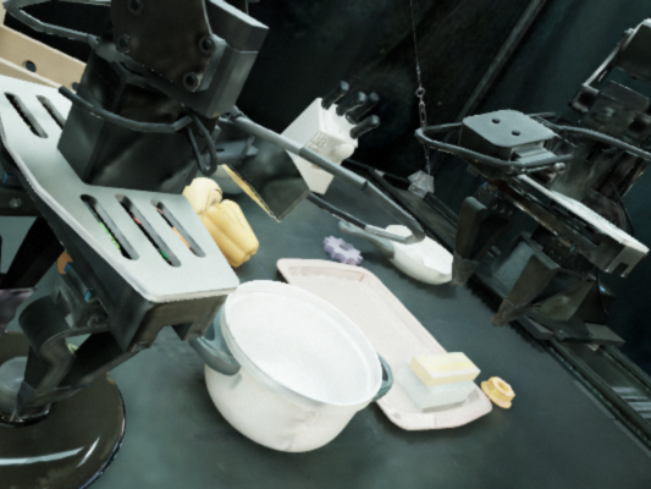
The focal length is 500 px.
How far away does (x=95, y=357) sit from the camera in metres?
0.214

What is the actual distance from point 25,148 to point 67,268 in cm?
4.8

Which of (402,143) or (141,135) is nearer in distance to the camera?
(141,135)

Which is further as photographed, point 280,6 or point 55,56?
point 280,6

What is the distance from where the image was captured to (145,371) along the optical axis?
315mm

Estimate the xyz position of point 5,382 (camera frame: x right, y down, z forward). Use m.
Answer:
(-0.151, 0.065, 0.229)

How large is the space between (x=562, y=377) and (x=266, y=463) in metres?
0.489

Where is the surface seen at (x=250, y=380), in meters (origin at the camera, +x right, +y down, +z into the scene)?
(-0.043, 0.079, 0.288)

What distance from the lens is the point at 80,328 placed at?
0.591 ft

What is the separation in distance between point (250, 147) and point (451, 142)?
962mm

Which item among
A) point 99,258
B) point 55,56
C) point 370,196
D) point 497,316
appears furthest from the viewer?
point 55,56

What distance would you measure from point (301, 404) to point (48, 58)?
49.2 centimetres

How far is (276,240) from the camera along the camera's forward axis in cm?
57.9

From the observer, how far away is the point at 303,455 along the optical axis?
1.057ft

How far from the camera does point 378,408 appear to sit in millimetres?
403

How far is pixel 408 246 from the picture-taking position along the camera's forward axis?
2.317ft

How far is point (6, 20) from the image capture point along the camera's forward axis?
0.656m
